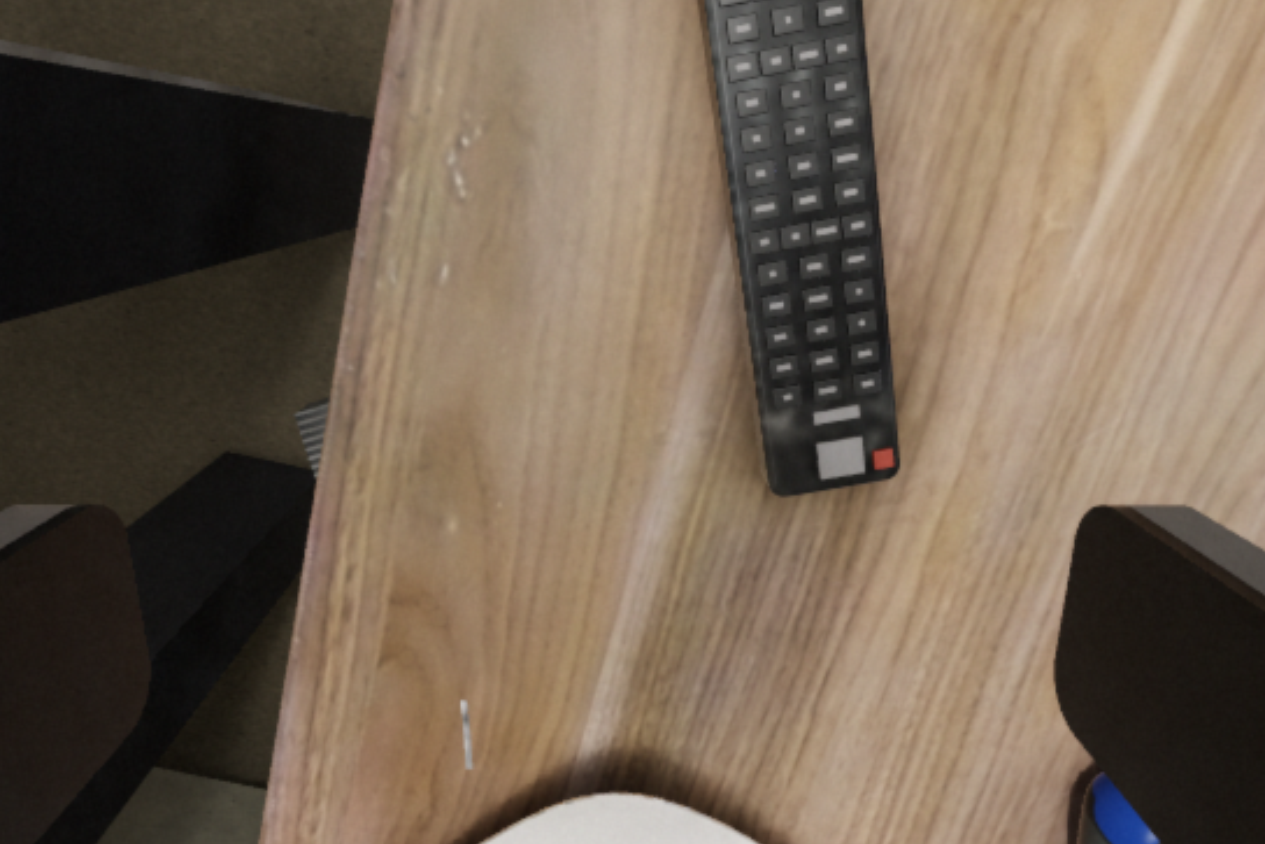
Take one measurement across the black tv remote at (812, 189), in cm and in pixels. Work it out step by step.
Actual size ~ 4.2 cm
Endpoints: (723, 196), (876, 184)
Size in the image = sqrt((876 - 723)**2 + (196 - 184)**2) = 153 px
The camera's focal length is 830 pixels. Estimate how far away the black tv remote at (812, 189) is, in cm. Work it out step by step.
Distance = focal length * actual size / size in the image = 830 * 4.2 / 153 = 22.8 cm
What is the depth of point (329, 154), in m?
0.935
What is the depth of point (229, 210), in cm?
71.2
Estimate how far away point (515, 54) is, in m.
0.237
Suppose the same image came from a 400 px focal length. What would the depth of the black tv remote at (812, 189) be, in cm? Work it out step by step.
Distance = focal length * actual size / size in the image = 400 * 4.2 / 153 = 11.0 cm
